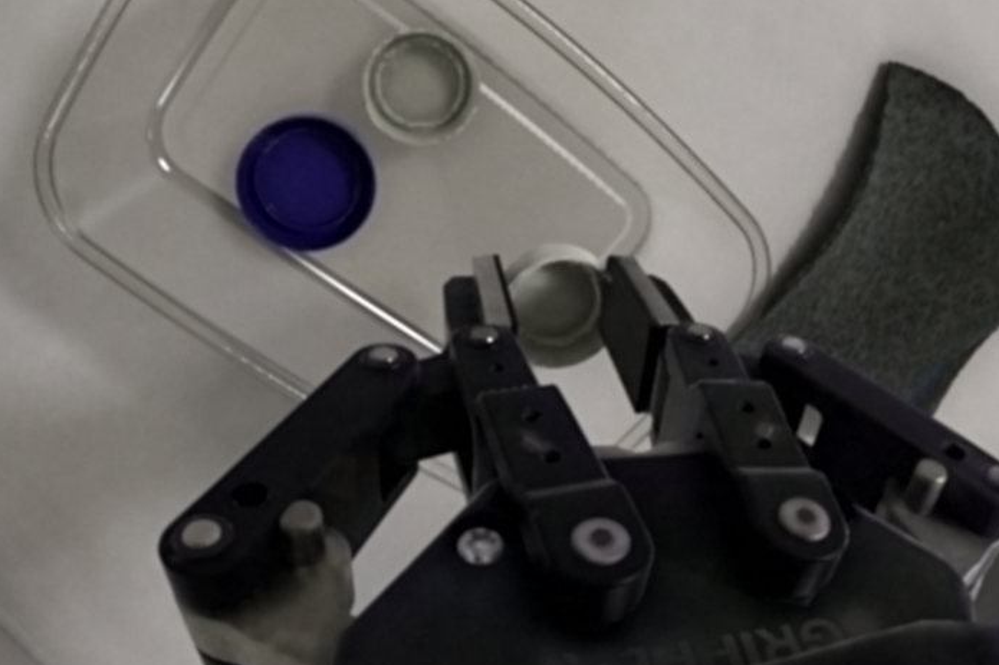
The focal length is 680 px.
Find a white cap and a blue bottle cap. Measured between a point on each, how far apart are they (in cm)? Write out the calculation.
White cap: pixel (406, 95), depth: about 19.2 cm
Blue bottle cap: pixel (327, 180), depth: about 20.3 cm
Difference in the image plane: about 3.3 cm
Depth difference = 20.3 - 19.2 = 1.1 cm
Distance = sqrt(difference in the image plane^2 + depth difference^2) = sqrt(3.3^2 + 1.1^2) = 3.5 cm
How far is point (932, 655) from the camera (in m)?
0.032
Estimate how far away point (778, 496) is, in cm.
7.1
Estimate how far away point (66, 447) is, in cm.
25.2
